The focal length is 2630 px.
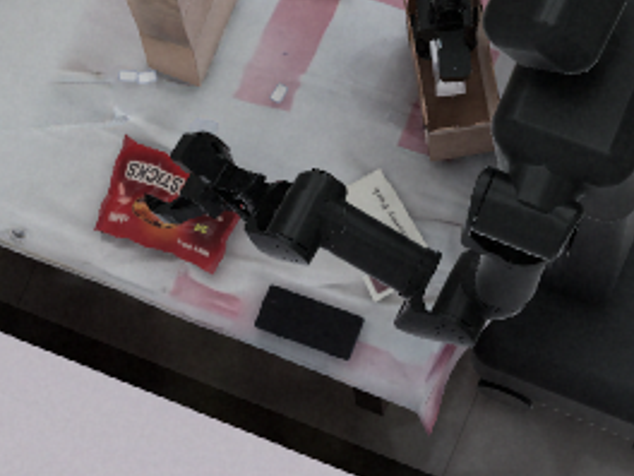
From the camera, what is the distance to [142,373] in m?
4.553

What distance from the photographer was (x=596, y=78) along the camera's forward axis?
3383mm

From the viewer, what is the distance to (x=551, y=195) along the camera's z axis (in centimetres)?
337.3

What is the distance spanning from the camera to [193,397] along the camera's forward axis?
4536 mm

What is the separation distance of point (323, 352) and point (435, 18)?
0.538 metres

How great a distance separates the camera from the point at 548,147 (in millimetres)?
3373

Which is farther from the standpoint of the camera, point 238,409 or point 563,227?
point 238,409

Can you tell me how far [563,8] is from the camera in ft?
10.688

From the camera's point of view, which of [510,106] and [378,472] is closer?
[510,106]

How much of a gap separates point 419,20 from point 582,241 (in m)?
0.413

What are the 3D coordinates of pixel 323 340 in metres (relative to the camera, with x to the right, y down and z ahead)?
(0.009, 0.156, 4.025)

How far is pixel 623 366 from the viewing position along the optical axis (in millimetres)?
4253

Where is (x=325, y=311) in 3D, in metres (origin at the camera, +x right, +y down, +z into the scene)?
(0.013, 0.112, 4.037)

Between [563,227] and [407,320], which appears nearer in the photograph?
[563,227]

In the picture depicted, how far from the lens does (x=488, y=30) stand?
10.943ft

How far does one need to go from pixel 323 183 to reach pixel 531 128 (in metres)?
0.412

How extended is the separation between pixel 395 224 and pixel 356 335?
185 millimetres

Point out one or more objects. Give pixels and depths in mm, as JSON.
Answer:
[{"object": "black phone", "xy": [298, 323], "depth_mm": 4034}]
